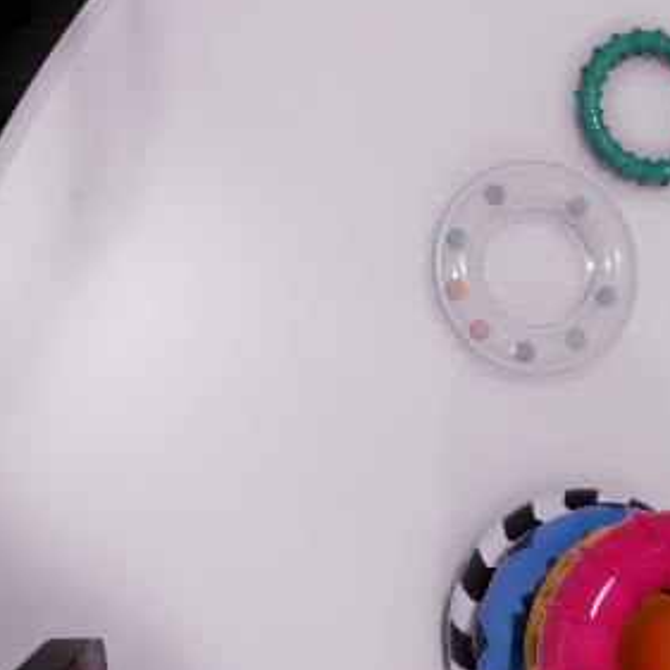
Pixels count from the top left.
Checking: how far is the clear ring at (494, 194) from pixel (358, 621)? Answer in a sentence.
A straight line from the clear ring at (494, 194) to pixel (358, 621) would be 0.162 metres long.
Is the ribbed ring at (582, 661) nearer to the point the photo was taken from than pixel (404, 420)?
Yes.
Is pixel (573, 137) more in the foreground than pixel (492, 647)?
No.
At what distance from the camera does the clear ring at (494, 194) appear? Answer in a sentence.
Seen from the camera, the clear ring at (494, 194) lies at a depth of 0.486 metres.
What is the depth value of pixel (358, 621)? Answer in a sentence.
The distance between the camera and pixel (358, 621) comes out to 0.484 metres.
Along the viewing direction, how far away is pixel (370, 342)? Answer in a sentence.
The range from the camera to pixel (370, 342) is 0.495 metres.
camera to pixel (482, 454) distance pls
Answer in a sentence.
From the look of it, pixel (482, 454) is 0.499 metres from the camera.
Quick one: depth of pixel (187, 251)? Answer in a sentence.
The photo places pixel (187, 251) at a depth of 0.484 metres.
